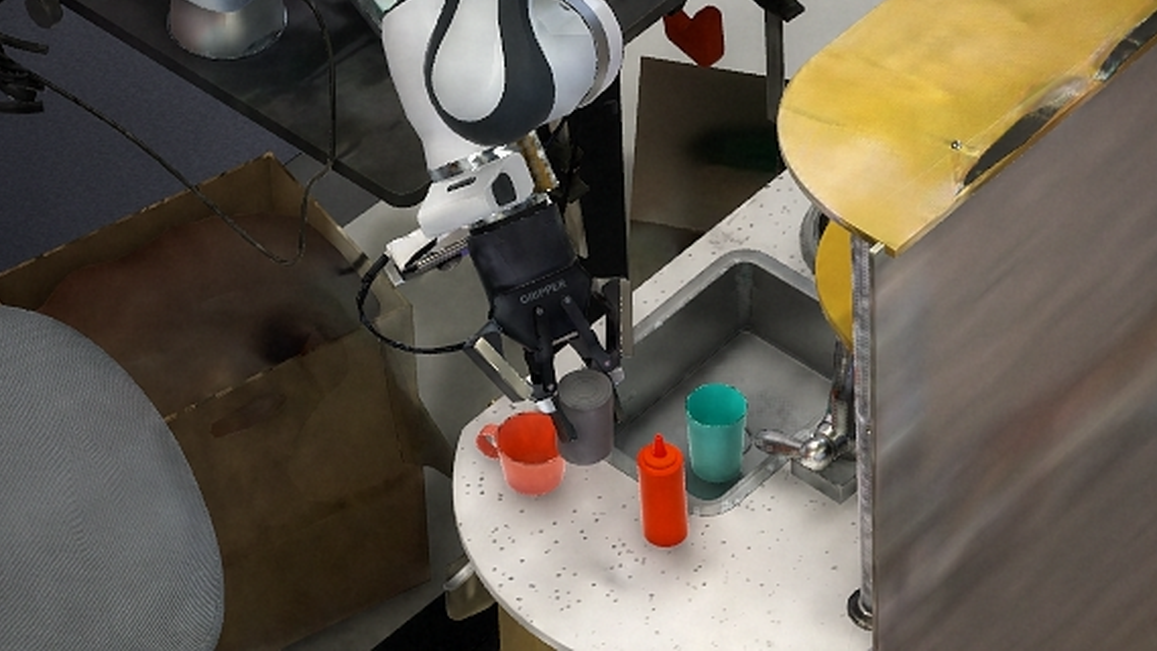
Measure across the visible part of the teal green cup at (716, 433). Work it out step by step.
Real size ≈ 7.6 cm
Endpoints: (716, 385), (716, 482)
Size in the image = 482 - 385 = 97 px
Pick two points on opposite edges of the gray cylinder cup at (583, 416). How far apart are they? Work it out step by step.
Real size ≈ 7.4 cm
Endpoints: (583, 368), (583, 465)
Size in the image = 465 - 368 = 97 px
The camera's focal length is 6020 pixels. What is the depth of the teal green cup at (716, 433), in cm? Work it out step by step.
Depth = focal length × real size / size in the image = 6020 × 7.6 / 97 = 471.7 cm
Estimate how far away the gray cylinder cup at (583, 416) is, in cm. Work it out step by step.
Depth = focal length × real size / size in the image = 6020 × 7.4 / 97 = 459.3 cm
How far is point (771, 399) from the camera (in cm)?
476.4
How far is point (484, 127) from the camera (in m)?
4.358
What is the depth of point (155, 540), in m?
4.718
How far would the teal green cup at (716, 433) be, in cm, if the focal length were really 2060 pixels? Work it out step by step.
Depth = focal length × real size / size in the image = 2060 × 7.6 / 97 = 161.4 cm
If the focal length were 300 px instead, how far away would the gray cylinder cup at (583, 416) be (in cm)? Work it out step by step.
Depth = focal length × real size / size in the image = 300 × 7.4 / 97 = 22.9 cm
